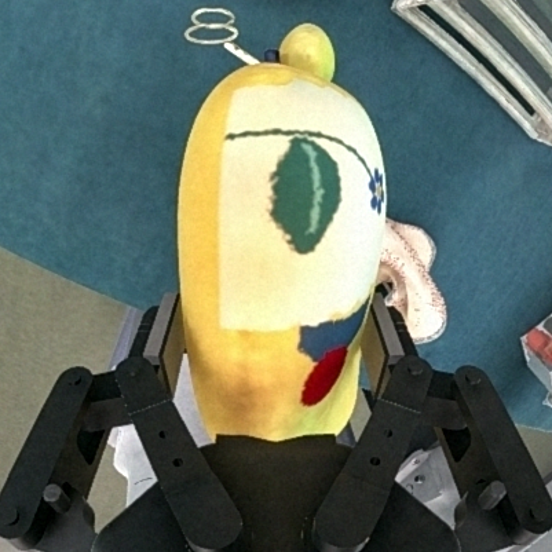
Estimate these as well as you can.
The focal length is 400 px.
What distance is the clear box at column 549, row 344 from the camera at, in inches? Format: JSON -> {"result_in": 18}
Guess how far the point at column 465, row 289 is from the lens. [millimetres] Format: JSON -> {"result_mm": 438}
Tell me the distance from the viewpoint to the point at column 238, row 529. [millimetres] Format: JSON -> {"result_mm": 68}
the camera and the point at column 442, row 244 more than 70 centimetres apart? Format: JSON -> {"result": false}
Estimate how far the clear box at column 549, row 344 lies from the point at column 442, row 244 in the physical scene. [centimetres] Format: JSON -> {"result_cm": 26}
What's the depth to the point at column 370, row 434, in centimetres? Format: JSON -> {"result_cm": 9}
